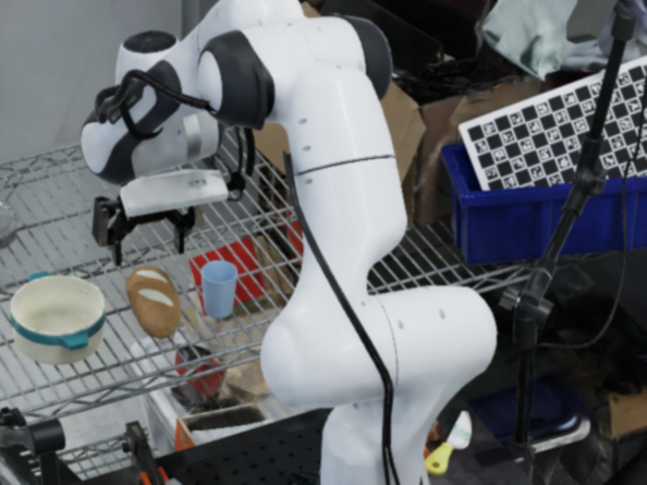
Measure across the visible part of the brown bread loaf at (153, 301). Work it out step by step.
Actual size ≈ 6.3 cm
Edges: (133, 310), (177, 292)
Size in pixels = √((177 - 133)² + (310 - 292)²) = 48 px
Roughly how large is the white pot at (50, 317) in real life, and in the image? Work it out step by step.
Actual size ≈ 12.4 cm
Edges: (10, 318), (105, 318)
Size in pixels = 105 - 10 = 95 px
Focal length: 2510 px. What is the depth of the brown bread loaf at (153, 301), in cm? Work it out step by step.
Distance from the camera = focal length · actual size / size in pixels = 2510 · 6.3 / 48 = 329.4 cm
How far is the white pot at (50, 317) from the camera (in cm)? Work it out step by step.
Distance from the camera = focal length · actual size / size in pixels = 2510 · 12.4 / 95 = 327.6 cm
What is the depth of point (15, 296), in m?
3.320
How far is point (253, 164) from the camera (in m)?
3.185
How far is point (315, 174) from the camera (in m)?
2.636
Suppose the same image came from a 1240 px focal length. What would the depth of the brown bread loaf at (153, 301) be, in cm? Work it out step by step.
Distance from the camera = focal length · actual size / size in pixels = 1240 · 6.3 / 48 = 162.8 cm
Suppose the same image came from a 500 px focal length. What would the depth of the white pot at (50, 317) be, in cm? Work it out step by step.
Distance from the camera = focal length · actual size / size in pixels = 500 · 12.4 / 95 = 65.3 cm
